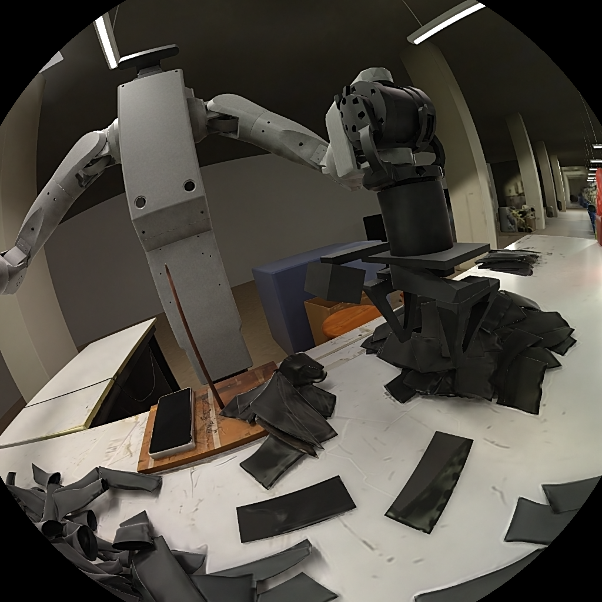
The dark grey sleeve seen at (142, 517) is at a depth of 0.155 metres.
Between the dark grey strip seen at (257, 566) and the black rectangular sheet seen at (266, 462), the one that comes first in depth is the dark grey strip.
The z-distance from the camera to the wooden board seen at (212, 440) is 0.277 metres.
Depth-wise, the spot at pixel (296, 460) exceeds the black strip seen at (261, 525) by 0.075 metres.
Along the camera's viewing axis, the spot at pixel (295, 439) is 0.252 metres out.
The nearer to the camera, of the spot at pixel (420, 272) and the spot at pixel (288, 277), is the spot at pixel (420, 272).
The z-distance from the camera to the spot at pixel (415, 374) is 0.301 metres.
